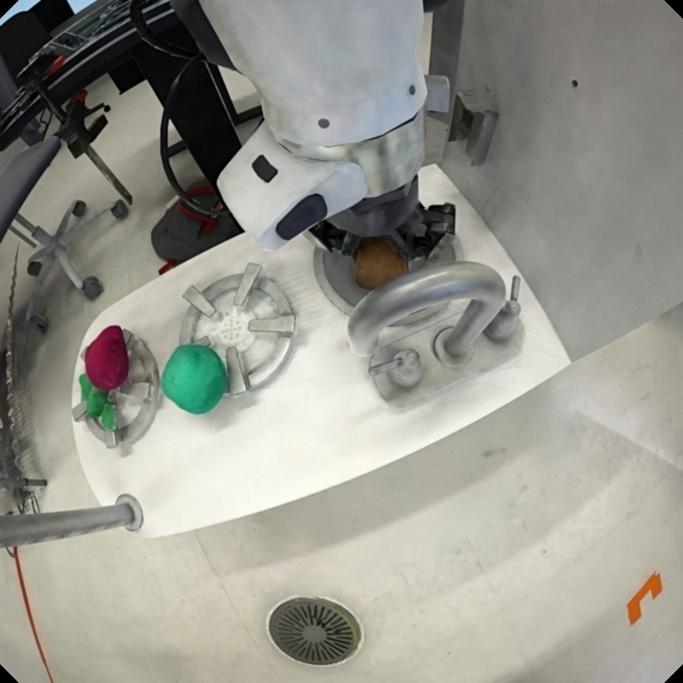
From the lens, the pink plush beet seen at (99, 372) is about 0.259 metres away.
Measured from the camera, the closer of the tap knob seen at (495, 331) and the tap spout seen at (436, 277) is the tap spout.
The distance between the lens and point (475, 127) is 0.241 metres.
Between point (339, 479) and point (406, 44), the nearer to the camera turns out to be point (406, 44).
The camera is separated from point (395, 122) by 0.121 metres.
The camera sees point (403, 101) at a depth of 0.114 metres.
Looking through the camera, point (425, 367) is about 0.281 metres away.
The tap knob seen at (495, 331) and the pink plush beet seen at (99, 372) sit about 0.381 metres from each other.
